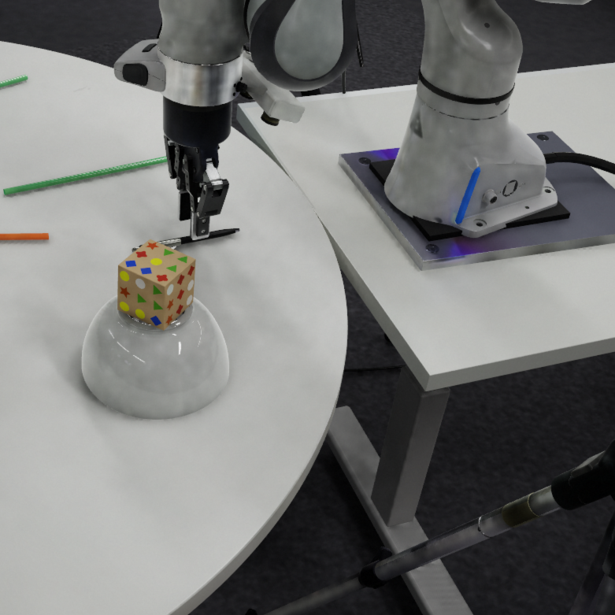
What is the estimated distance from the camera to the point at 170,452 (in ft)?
3.163

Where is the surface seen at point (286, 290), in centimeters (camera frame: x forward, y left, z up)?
(117.7, 2.5, 1.9)

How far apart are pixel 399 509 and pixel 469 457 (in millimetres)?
344

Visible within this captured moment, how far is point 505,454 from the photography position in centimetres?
204.2

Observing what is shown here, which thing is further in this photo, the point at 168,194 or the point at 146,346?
the point at 168,194

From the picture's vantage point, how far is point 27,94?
57.45 inches

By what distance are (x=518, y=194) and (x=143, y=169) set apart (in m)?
0.480

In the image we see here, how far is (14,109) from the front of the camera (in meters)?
1.422

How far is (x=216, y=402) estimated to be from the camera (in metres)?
1.023

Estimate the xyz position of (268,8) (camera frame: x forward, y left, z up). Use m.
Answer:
(0.954, 0.036, 0.273)

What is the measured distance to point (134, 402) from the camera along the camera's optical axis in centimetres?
98.3

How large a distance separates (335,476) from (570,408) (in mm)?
553

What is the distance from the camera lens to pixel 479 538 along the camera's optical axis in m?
0.981

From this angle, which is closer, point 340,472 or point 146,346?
point 146,346

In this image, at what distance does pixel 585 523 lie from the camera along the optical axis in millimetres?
1927

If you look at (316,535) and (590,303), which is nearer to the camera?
(590,303)

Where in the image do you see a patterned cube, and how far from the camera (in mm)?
(144, 298), 960 mm

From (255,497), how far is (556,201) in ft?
2.060

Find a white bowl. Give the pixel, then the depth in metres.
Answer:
[189,355], 0.984 metres
